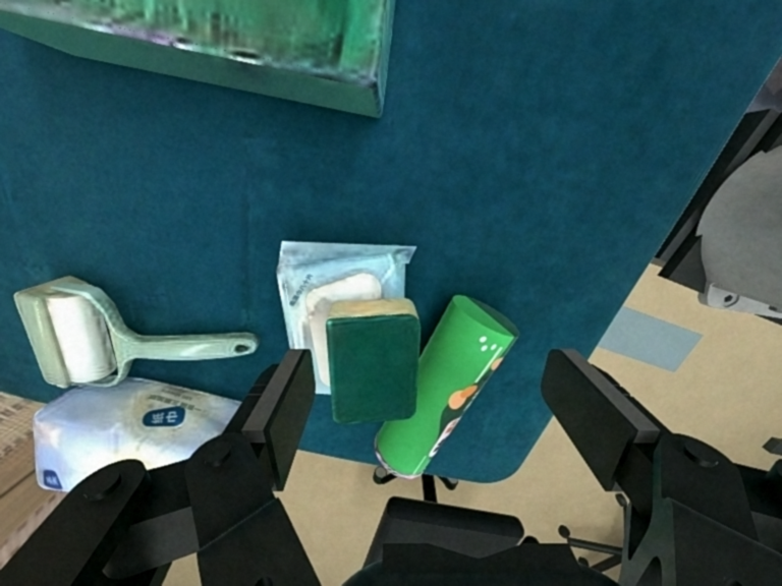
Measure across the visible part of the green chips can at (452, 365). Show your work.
True span ≈ 20.1 cm
Edges: (387, 463), (491, 308)
Apparent span = sqrt((491 - 387)^2 + (463 - 308)^2) = 187 px
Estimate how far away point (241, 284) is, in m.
0.302
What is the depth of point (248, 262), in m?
0.293
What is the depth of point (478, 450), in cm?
39.4
